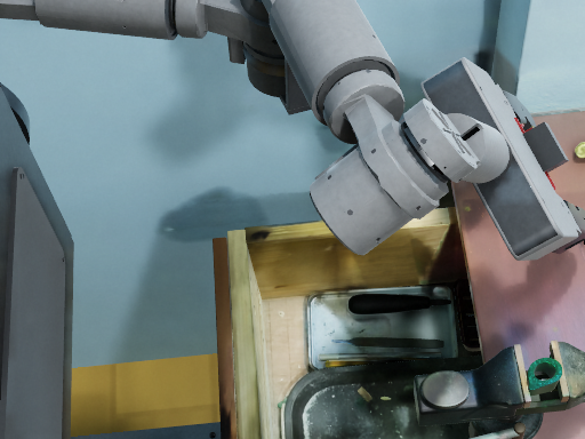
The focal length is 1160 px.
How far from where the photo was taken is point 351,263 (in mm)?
1444

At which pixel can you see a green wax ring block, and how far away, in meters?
[531,381], 1.102 meters

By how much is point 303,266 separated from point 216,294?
0.476ft

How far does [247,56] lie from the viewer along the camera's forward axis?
3.496ft

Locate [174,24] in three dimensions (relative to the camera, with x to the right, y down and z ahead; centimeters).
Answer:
(-10.8, -17.7, 105.4)

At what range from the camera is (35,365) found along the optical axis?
843 mm

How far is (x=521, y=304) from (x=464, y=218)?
0.123m

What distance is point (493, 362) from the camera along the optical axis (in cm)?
113.7

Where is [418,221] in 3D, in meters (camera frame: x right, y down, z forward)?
(0.150, 0.002, 1.378)

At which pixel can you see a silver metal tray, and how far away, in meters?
(441,322), 1.473 meters

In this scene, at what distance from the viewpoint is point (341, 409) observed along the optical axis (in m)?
1.424

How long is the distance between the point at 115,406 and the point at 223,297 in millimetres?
920

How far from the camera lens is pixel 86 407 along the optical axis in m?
2.189

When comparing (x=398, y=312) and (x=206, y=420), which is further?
(x=206, y=420)

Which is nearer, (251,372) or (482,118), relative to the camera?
(482,118)

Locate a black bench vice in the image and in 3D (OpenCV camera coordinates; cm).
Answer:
(454, 397), at (15.8, 17.4, 113.2)

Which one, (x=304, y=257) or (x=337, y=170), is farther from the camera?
(x=304, y=257)

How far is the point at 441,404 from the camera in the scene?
113.0cm

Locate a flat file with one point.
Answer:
(417,342)

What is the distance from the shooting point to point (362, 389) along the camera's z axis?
56.34 inches

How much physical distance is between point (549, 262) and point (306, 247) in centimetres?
29.0
